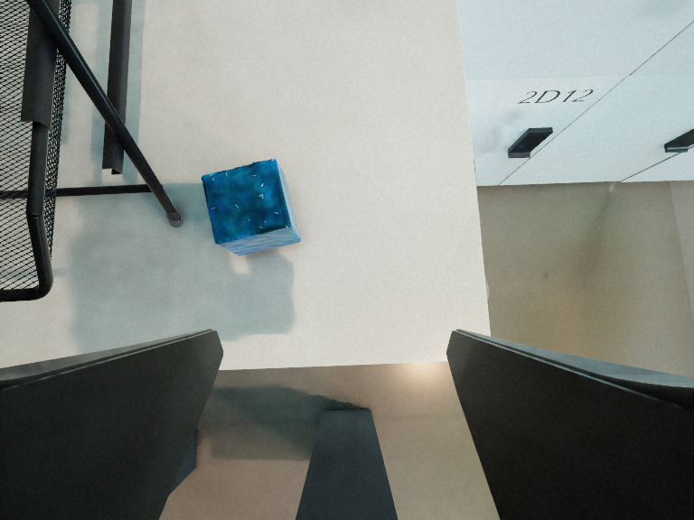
[INFO] the blue cube seen at (261, 223) depth from viewpoint: 263 mm
[INFO] measured depth of the spot at pixel (606, 20): 472 mm
[INFO] the spot at pixel (492, 195)/the spot at pixel (179, 161) closer to camera: the spot at pixel (179, 161)
